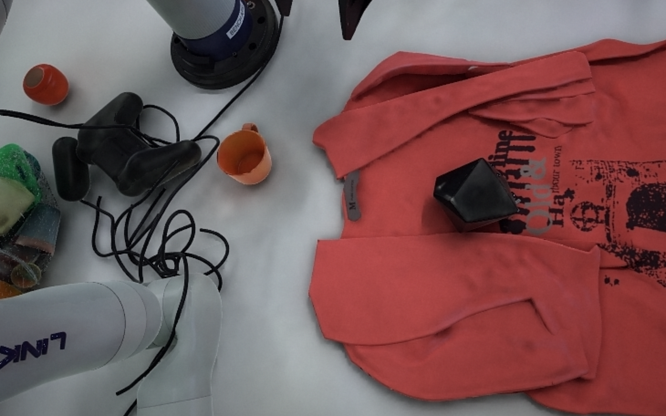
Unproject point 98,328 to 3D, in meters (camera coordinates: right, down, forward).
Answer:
(-0.174, 0.090, 0.327)

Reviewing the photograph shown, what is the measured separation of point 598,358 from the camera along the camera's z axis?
1.290 ft

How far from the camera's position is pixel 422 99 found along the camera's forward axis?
0.482 meters

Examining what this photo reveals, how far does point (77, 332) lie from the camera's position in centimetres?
30.6

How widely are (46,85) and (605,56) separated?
70.4 centimetres

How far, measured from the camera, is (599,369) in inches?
15.39

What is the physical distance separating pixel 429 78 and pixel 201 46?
0.285 meters

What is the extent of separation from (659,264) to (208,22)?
53.6 centimetres

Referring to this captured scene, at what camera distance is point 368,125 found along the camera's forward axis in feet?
1.633

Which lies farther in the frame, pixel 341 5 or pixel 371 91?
pixel 371 91

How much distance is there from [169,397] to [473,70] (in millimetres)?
464

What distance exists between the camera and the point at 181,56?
1.887ft

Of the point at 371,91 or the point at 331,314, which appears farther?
the point at 371,91

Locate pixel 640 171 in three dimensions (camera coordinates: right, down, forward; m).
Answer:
(0.300, -0.035, 0.425)

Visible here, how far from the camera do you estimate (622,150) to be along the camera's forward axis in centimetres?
43.5

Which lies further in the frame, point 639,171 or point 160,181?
point 160,181

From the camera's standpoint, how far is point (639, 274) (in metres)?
0.403
